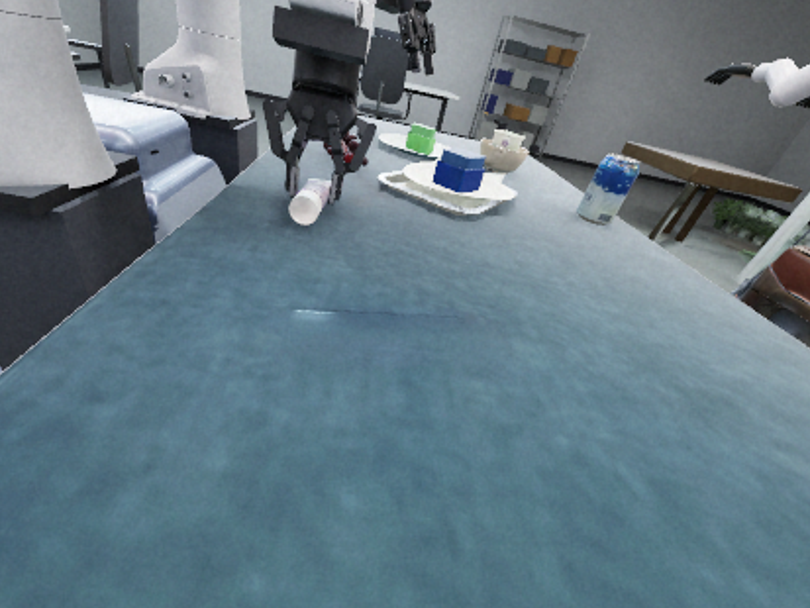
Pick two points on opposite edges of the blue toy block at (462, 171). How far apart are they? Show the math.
Actual span: about 8.8 cm
Endpoints: (435, 162), (482, 178)
Span in the image = sqrt((482 - 435)^2 + (178 - 162)^2) = 50 px
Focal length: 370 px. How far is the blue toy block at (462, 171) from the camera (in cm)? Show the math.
Depth = focal length * actual span / span in the image = 370 * 8.8 / 50 = 65.1 cm
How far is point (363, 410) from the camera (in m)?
0.23
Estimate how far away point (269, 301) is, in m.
0.30
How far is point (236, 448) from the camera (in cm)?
19.4
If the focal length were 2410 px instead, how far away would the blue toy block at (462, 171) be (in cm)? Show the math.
Depth = focal length * actual span / span in the image = 2410 * 8.8 / 50 = 424.2 cm
